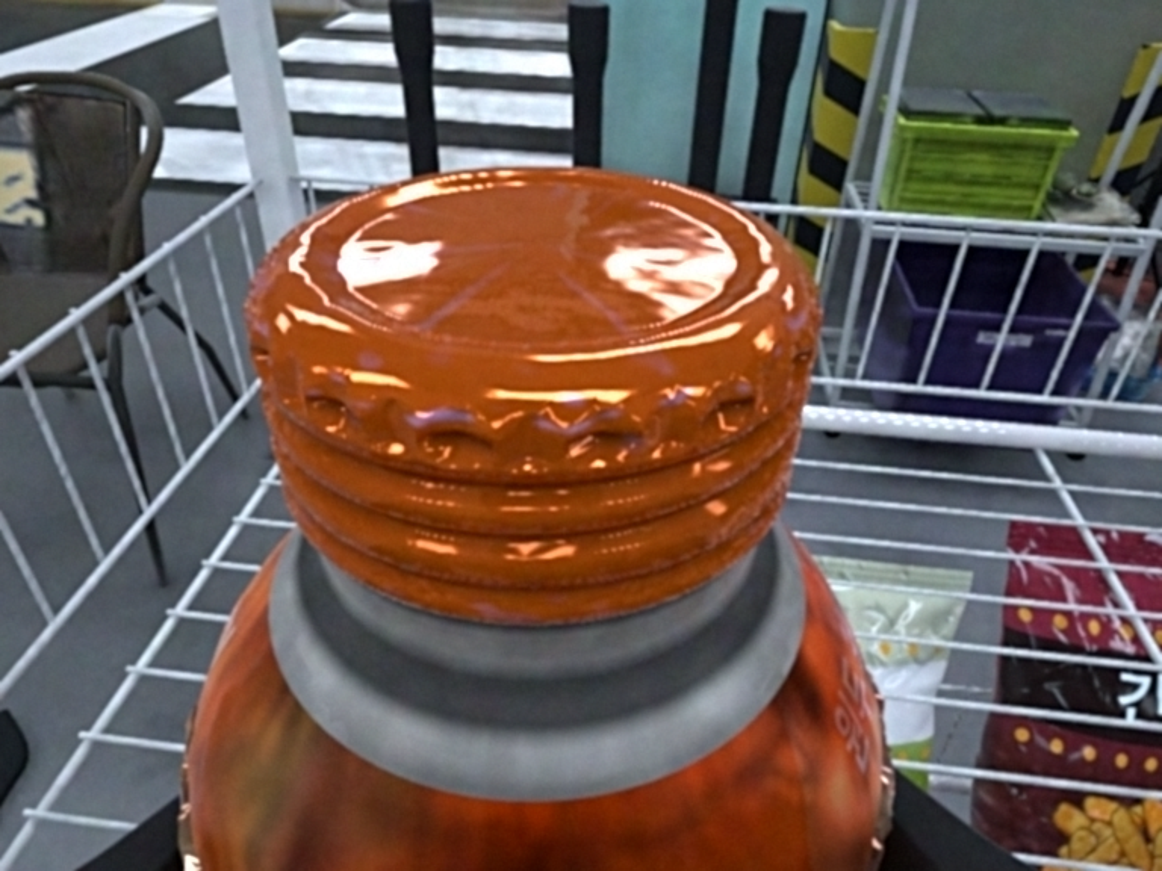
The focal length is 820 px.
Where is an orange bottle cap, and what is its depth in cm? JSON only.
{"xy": [560, 415], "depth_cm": 4.0}
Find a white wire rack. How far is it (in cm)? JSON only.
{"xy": [273, 154], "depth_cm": 32.4}
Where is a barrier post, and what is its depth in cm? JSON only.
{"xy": [782, 59], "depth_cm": 133.7}
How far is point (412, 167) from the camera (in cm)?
147.9
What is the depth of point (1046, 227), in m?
0.307
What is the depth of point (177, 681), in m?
1.261
